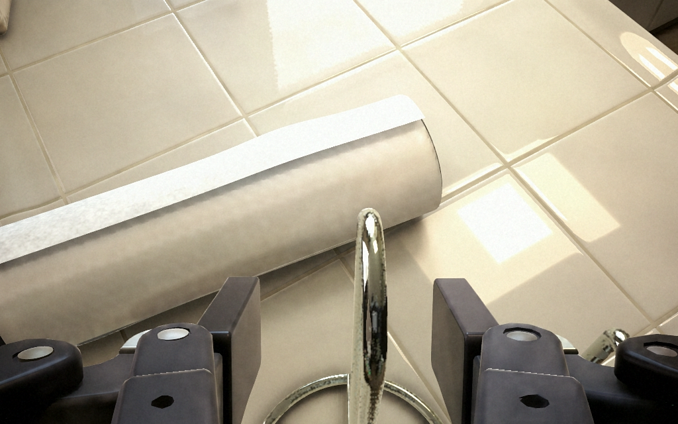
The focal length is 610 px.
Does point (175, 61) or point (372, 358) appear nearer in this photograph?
point (372, 358)

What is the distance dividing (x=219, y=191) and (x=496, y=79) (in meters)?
0.280

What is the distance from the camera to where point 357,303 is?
0.171 metres

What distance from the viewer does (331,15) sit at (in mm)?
573

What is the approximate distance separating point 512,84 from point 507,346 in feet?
1.546

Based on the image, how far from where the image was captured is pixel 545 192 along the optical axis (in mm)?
465

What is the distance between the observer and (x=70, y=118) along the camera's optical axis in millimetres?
510

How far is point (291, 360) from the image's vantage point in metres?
0.398

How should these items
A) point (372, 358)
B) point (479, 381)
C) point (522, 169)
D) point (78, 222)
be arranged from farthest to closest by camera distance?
1. point (522, 169)
2. point (78, 222)
3. point (372, 358)
4. point (479, 381)

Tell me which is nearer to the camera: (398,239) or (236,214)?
(236,214)

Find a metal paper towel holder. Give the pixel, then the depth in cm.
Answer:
(373, 330), 11.2 cm

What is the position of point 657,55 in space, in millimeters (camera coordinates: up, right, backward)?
(136, 278, -534)

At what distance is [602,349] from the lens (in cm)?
16.3

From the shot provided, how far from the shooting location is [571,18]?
1.862 ft

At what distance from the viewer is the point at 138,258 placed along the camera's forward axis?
0.356 m

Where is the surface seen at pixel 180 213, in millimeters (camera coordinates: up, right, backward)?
(-1, -94, -364)

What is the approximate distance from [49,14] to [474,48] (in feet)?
1.307

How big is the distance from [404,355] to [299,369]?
0.226ft
